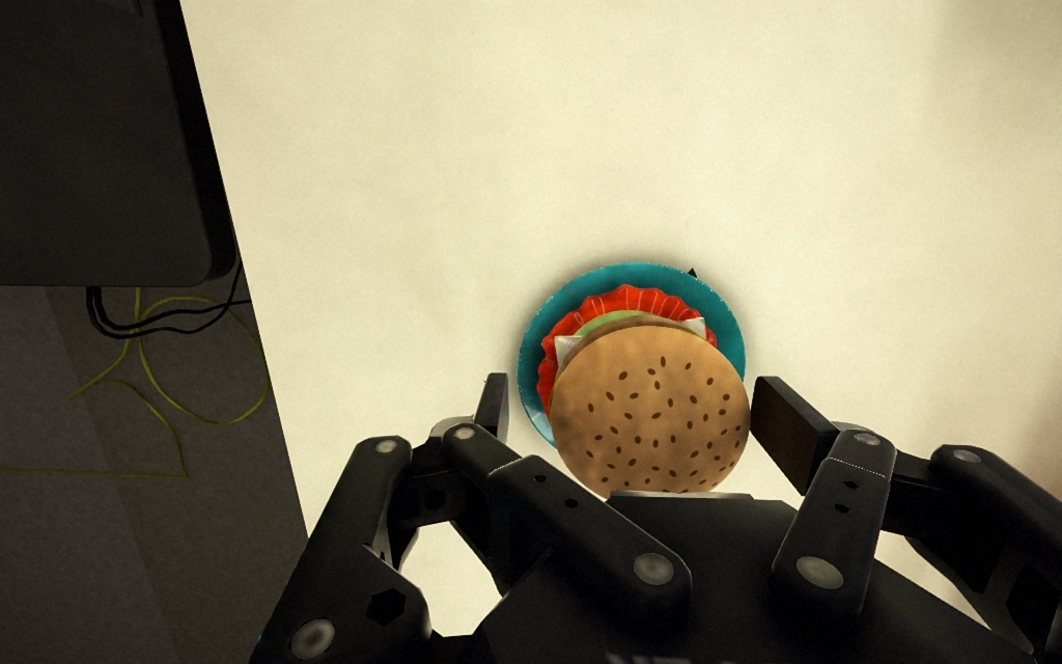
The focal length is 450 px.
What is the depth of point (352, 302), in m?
0.200
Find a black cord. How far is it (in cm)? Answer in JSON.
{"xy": [88, 307], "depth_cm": 23.7}
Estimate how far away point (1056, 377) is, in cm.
19.7
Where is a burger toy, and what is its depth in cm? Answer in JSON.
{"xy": [603, 367], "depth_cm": 14.1}
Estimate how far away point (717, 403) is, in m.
0.138
